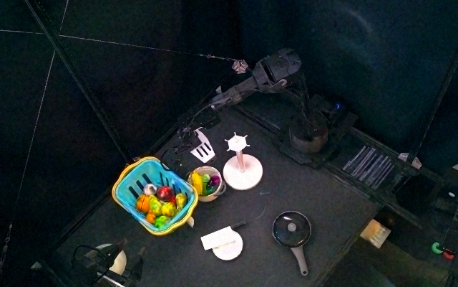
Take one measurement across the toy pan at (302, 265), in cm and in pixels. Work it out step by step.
Physical size ≈ 8.1 cm
Endpoints: (296, 247), (302, 274)
Size in the image = √((302 - 296)² + (274 - 247)²) = 28 px
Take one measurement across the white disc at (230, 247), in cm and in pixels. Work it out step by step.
Physical size ≈ 9.2 cm
Endpoints: (219, 257), (241, 238)
Size in the image = √((241 - 219)² + (257 - 238)²) = 29 px
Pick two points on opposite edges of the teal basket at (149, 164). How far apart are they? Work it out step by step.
Physical size ≈ 18.7 cm
Endpoints: (135, 218), (175, 173)
Size in the image = √((175 - 135)² + (218 - 173)²) = 60 px
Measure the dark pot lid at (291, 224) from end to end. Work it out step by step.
Physical size ≈ 11.3 cm
Endpoints: (291, 211), (291, 248)
Size in the image = 248 - 211 = 37 px
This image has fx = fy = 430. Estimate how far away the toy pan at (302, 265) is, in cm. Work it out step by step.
Depth = focal length · physical size / size in the image = 430 · 8.1 / 28 = 124.4 cm
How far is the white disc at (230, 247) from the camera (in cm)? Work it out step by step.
Depth = focal length · physical size / size in the image = 430 · 9.2 / 29 = 136.4 cm
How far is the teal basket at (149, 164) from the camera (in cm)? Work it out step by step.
Depth = focal length · physical size / size in the image = 430 · 18.7 / 60 = 134.0 cm
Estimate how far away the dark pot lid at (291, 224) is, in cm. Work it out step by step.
Depth = focal length · physical size / size in the image = 430 · 11.3 / 37 = 131.3 cm
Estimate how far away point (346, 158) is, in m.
1.490
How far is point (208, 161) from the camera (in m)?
1.300
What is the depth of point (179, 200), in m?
1.409
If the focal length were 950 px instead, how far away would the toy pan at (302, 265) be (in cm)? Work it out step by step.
Depth = focal length · physical size / size in the image = 950 · 8.1 / 28 = 274.8 cm
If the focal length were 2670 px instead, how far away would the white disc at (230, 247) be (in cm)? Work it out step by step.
Depth = focal length · physical size / size in the image = 2670 · 9.2 / 29 = 847.0 cm
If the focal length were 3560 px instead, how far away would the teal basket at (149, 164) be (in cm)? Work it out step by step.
Depth = focal length · physical size / size in the image = 3560 · 18.7 / 60 = 1109.5 cm
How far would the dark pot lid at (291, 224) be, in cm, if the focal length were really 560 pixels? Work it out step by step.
Depth = focal length · physical size / size in the image = 560 · 11.3 / 37 = 171.0 cm
